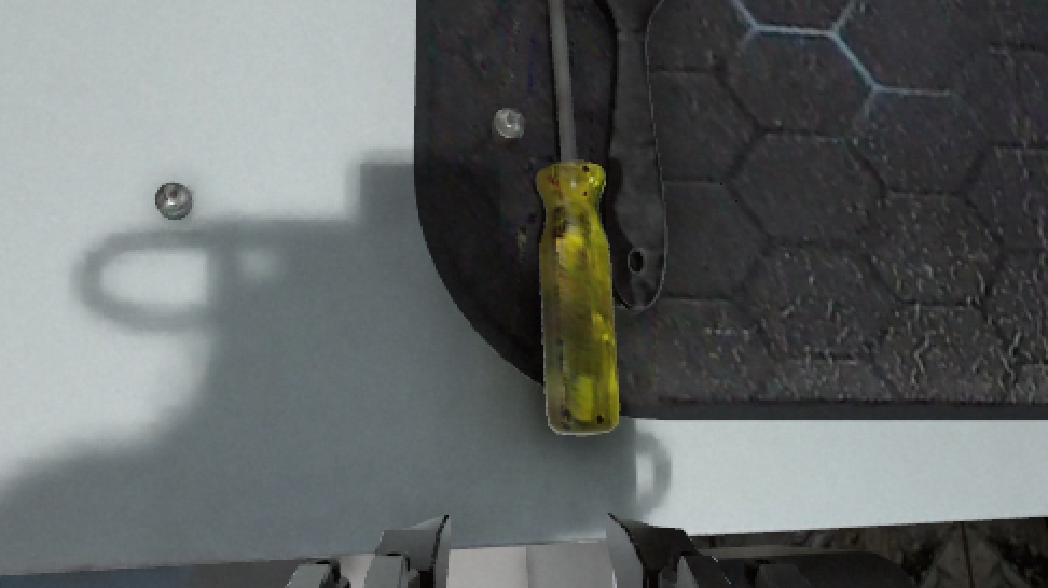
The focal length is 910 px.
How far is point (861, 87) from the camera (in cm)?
34.0
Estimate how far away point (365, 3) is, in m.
0.313
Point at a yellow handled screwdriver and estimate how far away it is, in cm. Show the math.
Pixel: (566, 300)
Opposite edges: (537, 183), (605, 180)
Apparent size = sqrt((605 - 537)^2 + (183 - 180)^2) = 68 px
Physical size ≈ 2.2 cm
Depth = focal length * physical size / apparent size = 910 * 2.2 / 68 = 29.4 cm
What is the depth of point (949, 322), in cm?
32.6
